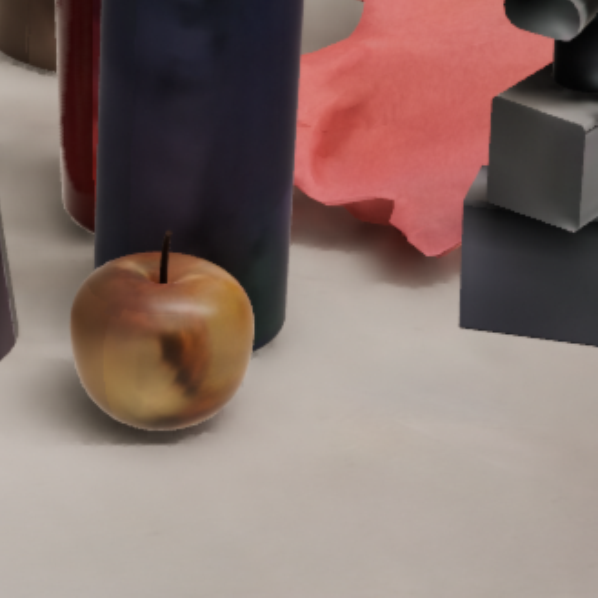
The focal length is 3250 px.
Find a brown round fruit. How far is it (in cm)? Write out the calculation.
Position in the image: (162, 311)
Opposite edges: (80, 381), (245, 294)
Size in pixels = √((245 − 80)² + (381 − 294)²) = 187 px
Real size ≈ 6.6 cm
Depth = focal length × real size / size in pixels = 3250 × 6.6 / 187 = 114.7 cm
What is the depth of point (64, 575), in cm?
106.6
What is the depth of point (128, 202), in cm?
117.4
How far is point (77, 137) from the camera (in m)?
1.270
